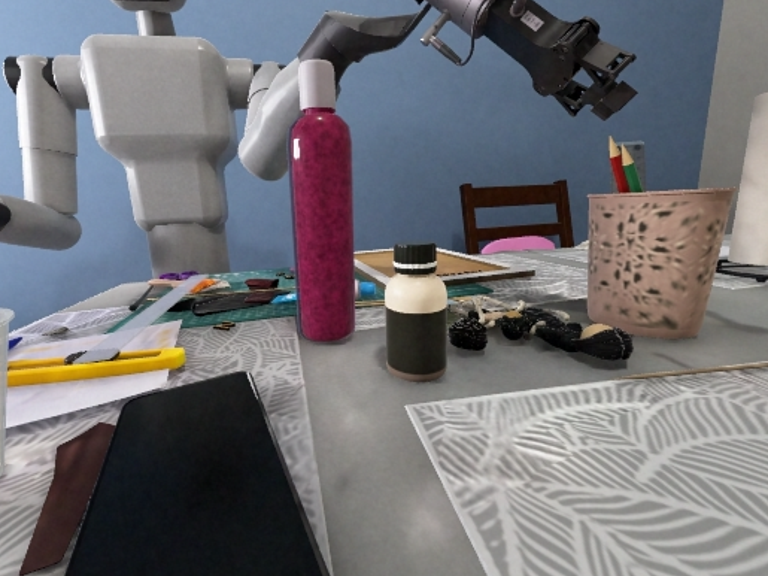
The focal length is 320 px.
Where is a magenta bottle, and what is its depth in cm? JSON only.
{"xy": [328, 136], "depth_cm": 24.9}
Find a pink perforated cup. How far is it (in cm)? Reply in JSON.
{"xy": [628, 287], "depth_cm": 27.1}
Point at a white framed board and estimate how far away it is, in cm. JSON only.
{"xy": [492, 267], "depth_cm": 54.4}
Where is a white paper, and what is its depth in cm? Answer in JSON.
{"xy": [18, 397], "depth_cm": 21.9}
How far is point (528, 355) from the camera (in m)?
0.25
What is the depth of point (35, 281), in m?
1.05
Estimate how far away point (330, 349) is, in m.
0.28
